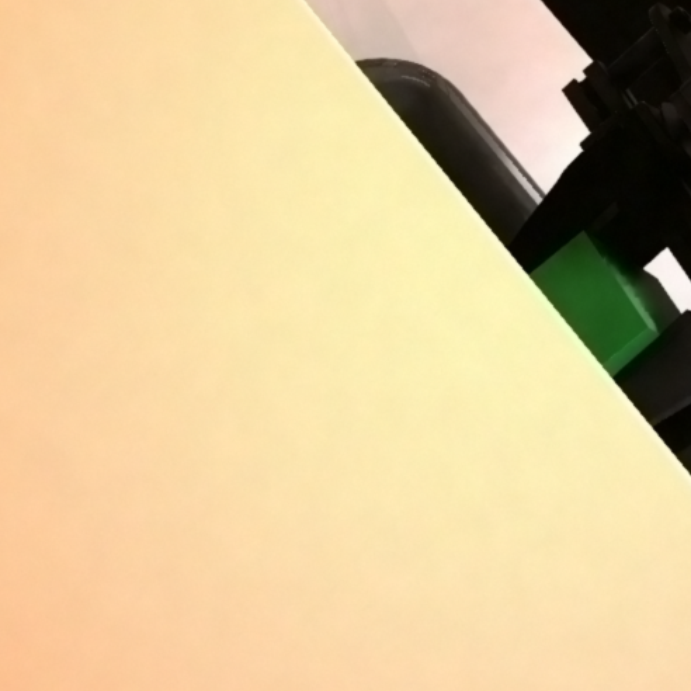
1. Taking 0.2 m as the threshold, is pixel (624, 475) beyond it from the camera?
Yes
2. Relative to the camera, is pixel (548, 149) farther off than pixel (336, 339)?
Yes
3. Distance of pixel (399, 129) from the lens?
About 0.441 m from the camera.
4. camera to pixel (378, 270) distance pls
It's 0.431 m away.
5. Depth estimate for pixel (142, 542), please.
Pixel (142, 542) sits about 0.415 m away.
